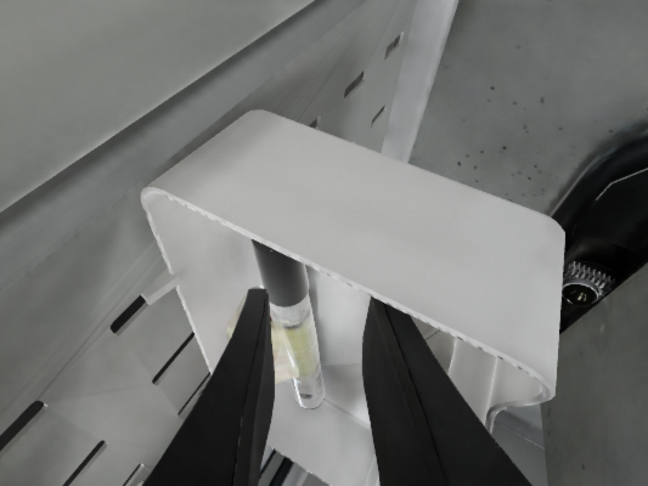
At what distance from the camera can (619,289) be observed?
1.876ft

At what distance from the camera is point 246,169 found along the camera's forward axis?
0.09 meters

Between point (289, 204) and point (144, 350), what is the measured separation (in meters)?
0.07

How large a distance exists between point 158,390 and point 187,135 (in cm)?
9.3

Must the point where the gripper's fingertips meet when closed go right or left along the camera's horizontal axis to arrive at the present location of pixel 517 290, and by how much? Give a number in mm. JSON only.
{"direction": "right", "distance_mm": 36}

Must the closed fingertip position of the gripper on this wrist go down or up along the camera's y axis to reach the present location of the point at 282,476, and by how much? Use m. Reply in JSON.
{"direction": "down", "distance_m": 0.295}

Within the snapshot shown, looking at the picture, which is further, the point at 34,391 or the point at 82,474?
the point at 82,474

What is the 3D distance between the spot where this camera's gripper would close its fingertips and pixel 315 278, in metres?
0.04

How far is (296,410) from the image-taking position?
240mm

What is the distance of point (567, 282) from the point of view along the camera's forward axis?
622mm

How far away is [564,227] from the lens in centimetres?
66.2

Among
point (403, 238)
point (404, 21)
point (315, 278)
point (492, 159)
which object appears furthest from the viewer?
point (492, 159)

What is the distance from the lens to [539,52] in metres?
0.58

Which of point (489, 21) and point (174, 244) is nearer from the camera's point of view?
point (174, 244)

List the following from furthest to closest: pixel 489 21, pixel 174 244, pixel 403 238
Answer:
pixel 489 21
pixel 174 244
pixel 403 238

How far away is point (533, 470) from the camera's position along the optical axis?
1.20 meters

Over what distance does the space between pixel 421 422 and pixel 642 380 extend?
556 millimetres

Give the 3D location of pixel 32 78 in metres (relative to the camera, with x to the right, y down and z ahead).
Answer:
(-0.027, -0.015, 0.035)

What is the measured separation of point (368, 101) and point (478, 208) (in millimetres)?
136

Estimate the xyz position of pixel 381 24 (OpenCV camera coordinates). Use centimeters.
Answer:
(2.4, -9.3, 17.4)

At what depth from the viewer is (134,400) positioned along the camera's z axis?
0.407 feet

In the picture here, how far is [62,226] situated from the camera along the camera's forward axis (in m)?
0.07

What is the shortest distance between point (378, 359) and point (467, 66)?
658 mm

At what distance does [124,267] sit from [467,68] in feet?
2.19

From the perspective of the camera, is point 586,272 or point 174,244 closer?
point 174,244

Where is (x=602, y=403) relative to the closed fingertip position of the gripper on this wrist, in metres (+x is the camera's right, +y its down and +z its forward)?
(0.358, 0.189, 0.436)

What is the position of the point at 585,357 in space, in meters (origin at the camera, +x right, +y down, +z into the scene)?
(0.376, 0.166, 0.605)
